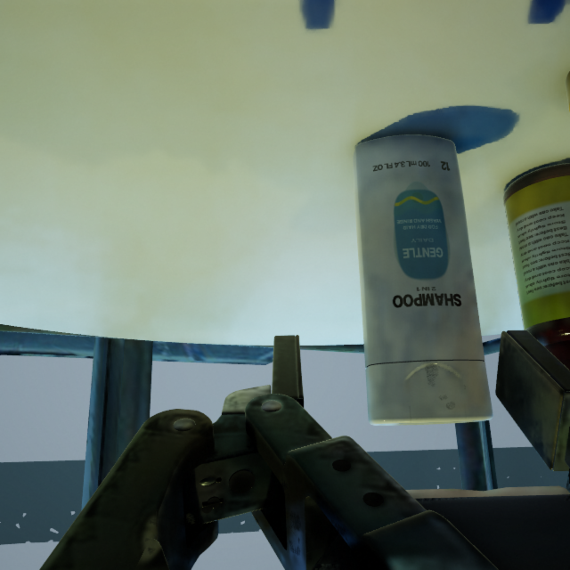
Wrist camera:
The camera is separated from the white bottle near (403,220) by 22.8 cm.
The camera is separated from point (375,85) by 20.8 cm.
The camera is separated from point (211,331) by 60.5 cm.
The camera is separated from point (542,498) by 9.3 cm.
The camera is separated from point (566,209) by 26.0 cm.
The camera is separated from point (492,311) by 55.2 cm.
